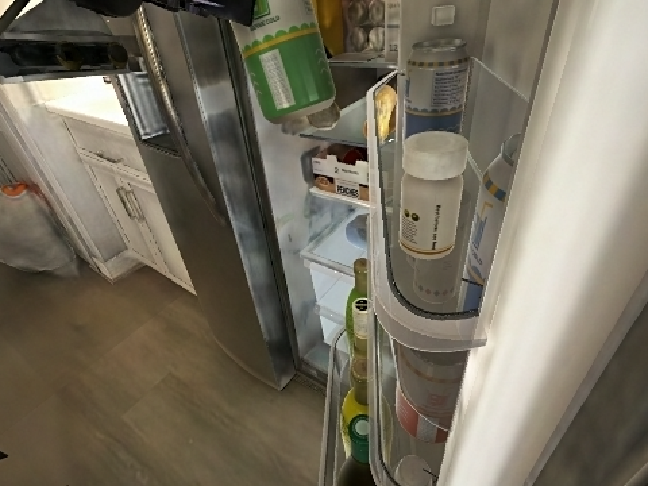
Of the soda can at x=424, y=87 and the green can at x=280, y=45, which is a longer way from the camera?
The soda can.
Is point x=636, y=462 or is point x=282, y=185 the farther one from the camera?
Point x=282, y=185.
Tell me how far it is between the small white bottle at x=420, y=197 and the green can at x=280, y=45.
15.2 centimetres.
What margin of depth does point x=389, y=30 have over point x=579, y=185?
58.4 centimetres.
